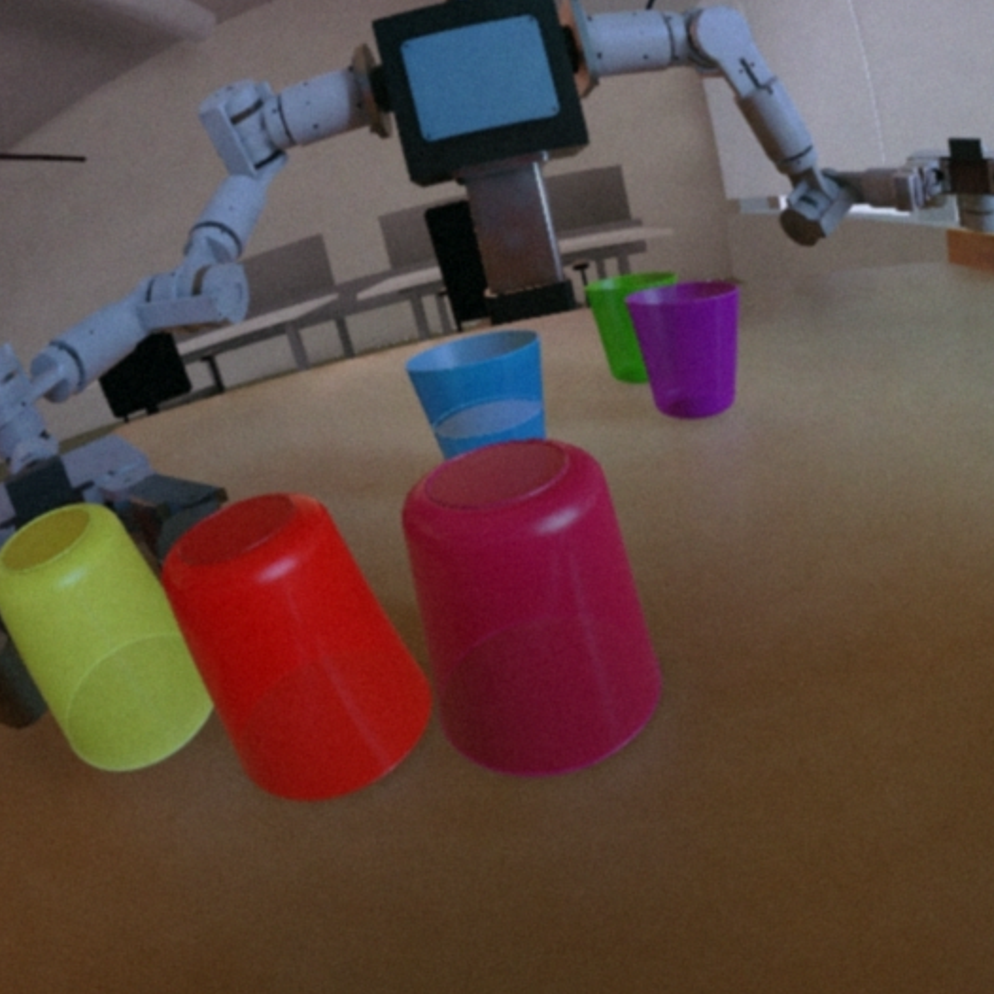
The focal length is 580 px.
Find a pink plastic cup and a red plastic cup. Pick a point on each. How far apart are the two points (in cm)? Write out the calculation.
Pink plastic cup: at (547, 590), depth ~ 13.7 cm
Red plastic cup: at (265, 569), depth ~ 14.2 cm
Difference in the image plane ~ 7.3 cm
Depth difference = 14.2 - 13.7 = 0.5 cm
Straight-line distance = sqrt(difference in the image plane**2 + depth difference**2) = sqrt(7.3**2 + 0.5**2) = 7.3 cm
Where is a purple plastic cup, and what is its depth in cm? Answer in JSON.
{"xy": [681, 359], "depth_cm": 34.5}
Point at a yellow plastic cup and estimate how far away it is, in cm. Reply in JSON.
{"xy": [91, 592], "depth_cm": 15.1}
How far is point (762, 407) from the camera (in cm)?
36.5
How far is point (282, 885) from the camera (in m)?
0.13
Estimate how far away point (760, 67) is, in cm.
72.0
